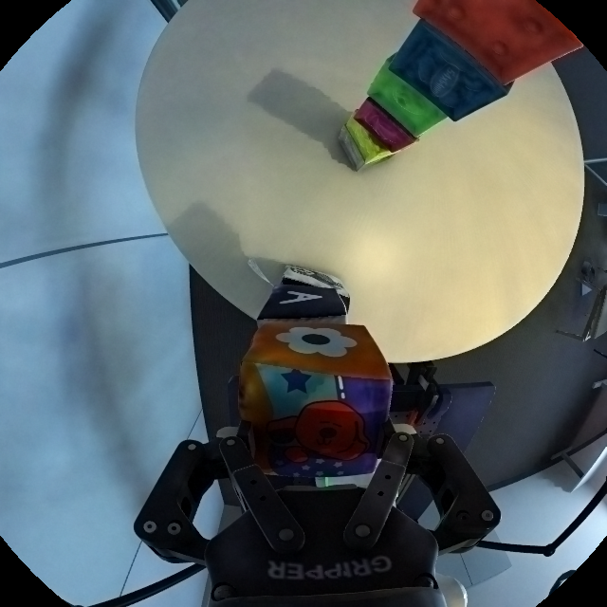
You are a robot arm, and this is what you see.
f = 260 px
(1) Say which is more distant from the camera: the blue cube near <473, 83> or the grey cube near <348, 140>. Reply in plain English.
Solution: Of the pair the blue cube near <473, 83> and the grey cube near <348, 140>, the one farther out is the grey cube.
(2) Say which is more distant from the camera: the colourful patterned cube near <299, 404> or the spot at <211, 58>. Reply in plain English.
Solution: Of the pair the colourful patterned cube near <299, 404> and the spot at <211, 58>, the one farther out is the spot at <211, 58>.
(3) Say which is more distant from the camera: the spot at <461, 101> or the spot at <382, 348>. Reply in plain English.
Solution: Of the pair the spot at <461, 101> and the spot at <382, 348>, the one farther out is the spot at <382, 348>.
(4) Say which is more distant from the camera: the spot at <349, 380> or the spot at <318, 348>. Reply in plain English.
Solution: Of the pair the spot at <349, 380> and the spot at <318, 348>, the one farther out is the spot at <318, 348>.
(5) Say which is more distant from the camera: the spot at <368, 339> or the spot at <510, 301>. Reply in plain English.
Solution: Of the pair the spot at <368, 339> and the spot at <510, 301>, the one farther out is the spot at <510, 301>.
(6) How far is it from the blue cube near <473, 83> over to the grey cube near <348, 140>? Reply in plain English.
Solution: The direct distance between the blue cube near <473, 83> and the grey cube near <348, 140> works out to 225 mm.
